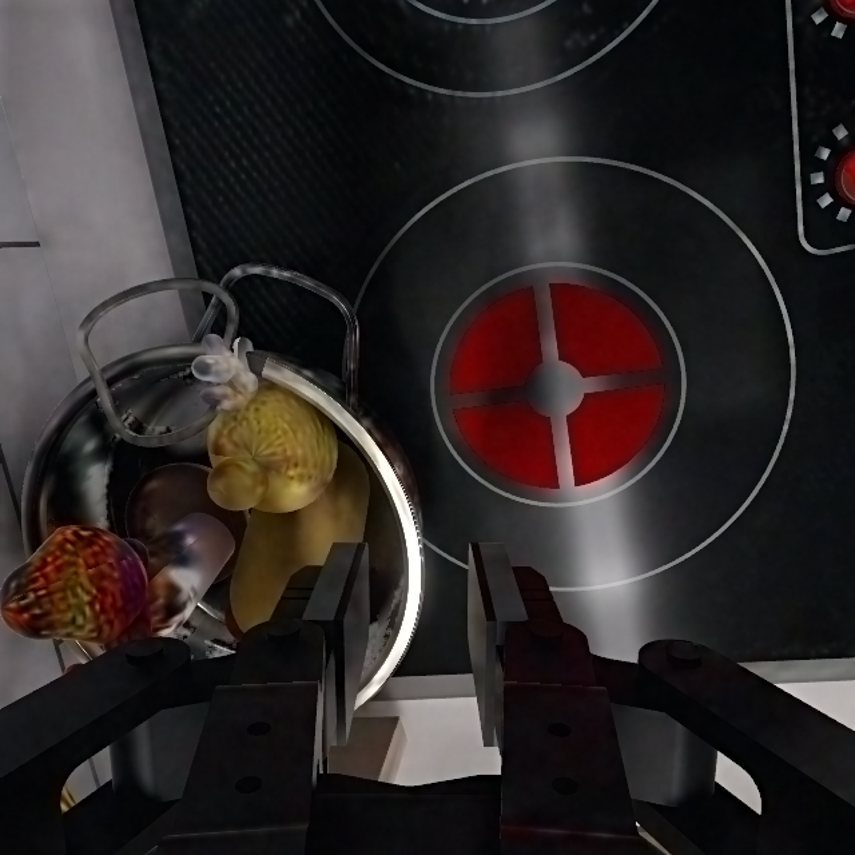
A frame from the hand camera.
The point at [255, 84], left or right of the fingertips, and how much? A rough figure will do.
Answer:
My estimate is 4 cm left.
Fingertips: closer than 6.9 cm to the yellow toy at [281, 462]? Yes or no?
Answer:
yes
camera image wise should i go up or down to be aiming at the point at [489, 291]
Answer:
Direction: up.
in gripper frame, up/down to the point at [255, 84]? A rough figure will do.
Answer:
Just 11 cm up.
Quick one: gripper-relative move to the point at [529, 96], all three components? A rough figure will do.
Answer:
Head 2 cm right, 10 cm up and 4 cm forward.
